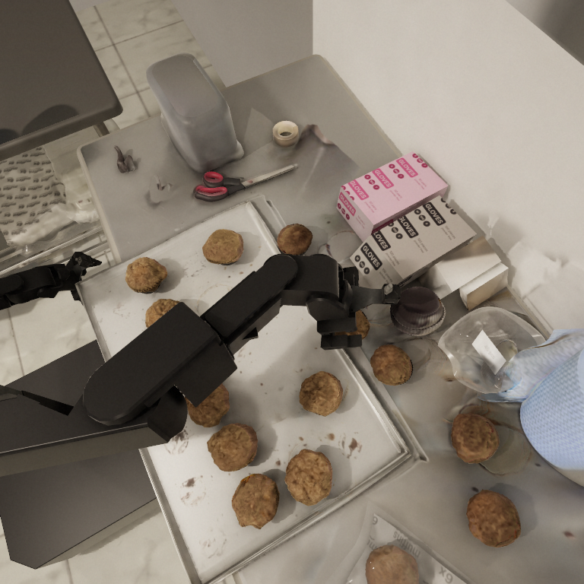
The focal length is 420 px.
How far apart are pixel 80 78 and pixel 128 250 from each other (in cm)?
60.2

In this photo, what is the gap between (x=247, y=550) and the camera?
0.673m

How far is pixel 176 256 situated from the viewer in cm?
90.2

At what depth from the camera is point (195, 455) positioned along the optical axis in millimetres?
737

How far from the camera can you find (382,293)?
2.188 feet

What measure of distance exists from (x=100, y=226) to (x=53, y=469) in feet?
2.996

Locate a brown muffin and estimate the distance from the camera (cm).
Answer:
(232,440), 69.4 cm

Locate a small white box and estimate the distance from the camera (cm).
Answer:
(451, 273), 78.9 cm

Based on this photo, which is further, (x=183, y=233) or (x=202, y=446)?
(x=183, y=233)

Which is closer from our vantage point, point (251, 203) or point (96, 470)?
point (251, 203)

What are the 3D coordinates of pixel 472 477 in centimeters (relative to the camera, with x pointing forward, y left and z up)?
(70.6, -30.2, -31.1)

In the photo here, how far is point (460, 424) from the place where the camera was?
69.4 cm

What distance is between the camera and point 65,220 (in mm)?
1690

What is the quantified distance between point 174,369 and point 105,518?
44.04 inches

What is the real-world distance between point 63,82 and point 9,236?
76.1 cm

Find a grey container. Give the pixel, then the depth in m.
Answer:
[212, 141], 0.902 m

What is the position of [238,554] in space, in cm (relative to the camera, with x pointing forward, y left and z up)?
(67.2, 8.5, -41.8)

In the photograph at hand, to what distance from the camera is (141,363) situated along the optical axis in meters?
0.502

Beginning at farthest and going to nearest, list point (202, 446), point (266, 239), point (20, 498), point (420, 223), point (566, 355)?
point (20, 498) → point (266, 239) → point (420, 223) → point (202, 446) → point (566, 355)

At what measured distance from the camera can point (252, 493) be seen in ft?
2.176
